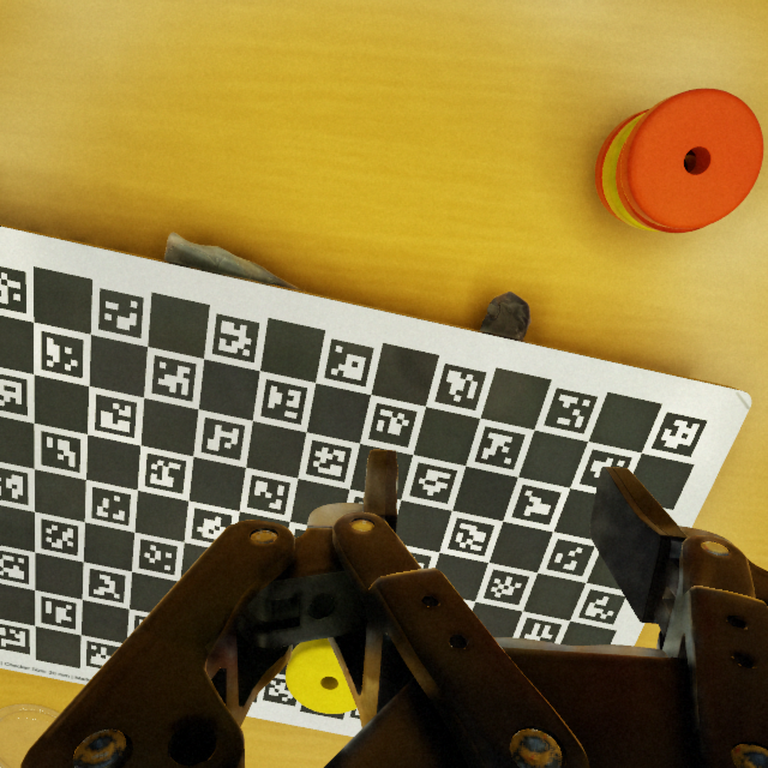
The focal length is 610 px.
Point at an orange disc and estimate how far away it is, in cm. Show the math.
Position in the image: (733, 129)
Edges: (671, 96), (713, 223)
Apparent size = sqrt((713 - 671)^2 + (223 - 96)^2) = 134 px
Real size ≈ 3.8 cm
Depth = focal length * real size / apparent size = 610 * 3.8 / 134 = 17.3 cm
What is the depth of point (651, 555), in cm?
13.2
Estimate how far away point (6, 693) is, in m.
0.289
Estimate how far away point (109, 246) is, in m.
0.223
